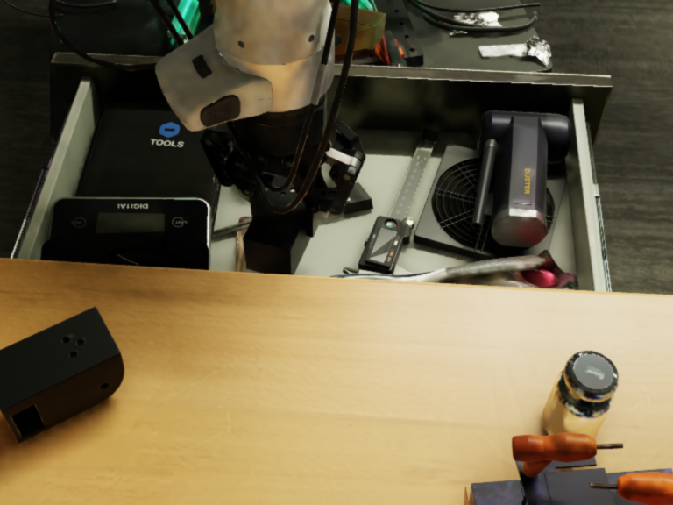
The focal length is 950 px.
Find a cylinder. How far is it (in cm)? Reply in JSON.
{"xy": [565, 410], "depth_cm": 59.2}
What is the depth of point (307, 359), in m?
0.664
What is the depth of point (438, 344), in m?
0.669
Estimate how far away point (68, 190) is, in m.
0.941
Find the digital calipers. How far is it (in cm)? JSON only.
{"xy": [385, 237], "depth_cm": 90.3}
